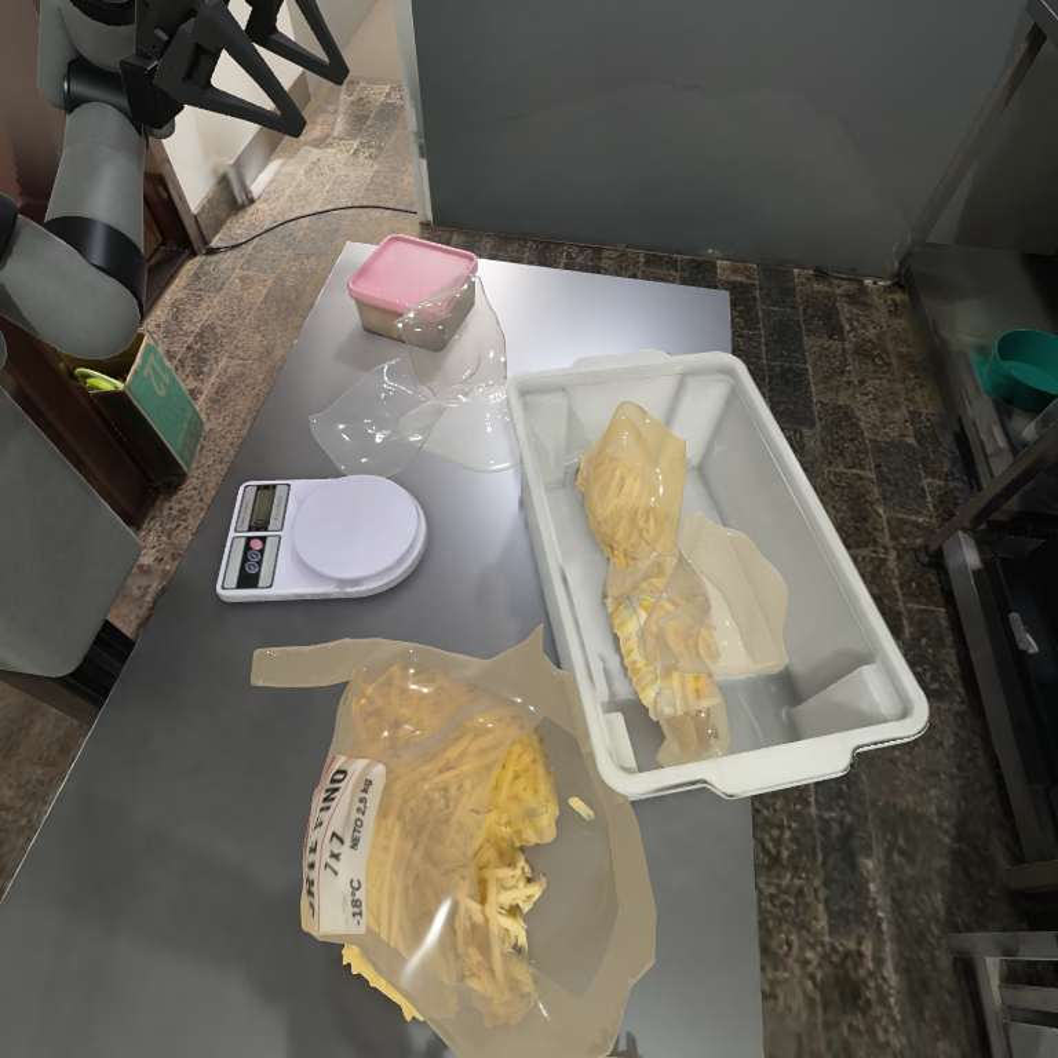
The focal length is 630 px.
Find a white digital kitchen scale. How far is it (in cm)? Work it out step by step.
Pixel: (273, 561)
Opposite edges: (227, 541), (427, 533)
Span in pixels = √((427 − 227)² + (541 − 533)²) = 200 px
Actual span ≈ 22.6 cm
Depth = focal length × actual span ÷ span in pixels = 630 × 22.6 ÷ 200 = 71.2 cm
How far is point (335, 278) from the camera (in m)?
1.020
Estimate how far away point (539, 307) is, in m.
0.998
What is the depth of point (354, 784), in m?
0.470
